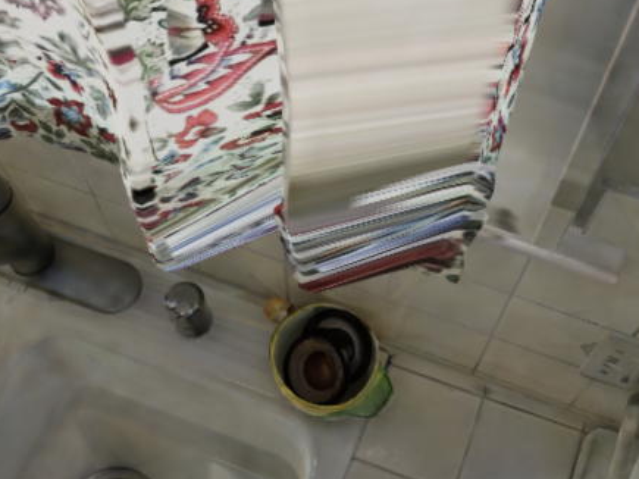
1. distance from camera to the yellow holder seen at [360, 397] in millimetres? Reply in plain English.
The yellow holder seen at [360, 397] is at a depth of 925 mm.
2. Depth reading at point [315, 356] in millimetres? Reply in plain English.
The camera sees point [315, 356] at a depth of 987 mm.
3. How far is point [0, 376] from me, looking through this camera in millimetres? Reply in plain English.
The distance between the lens and point [0, 376] is 1046 mm.
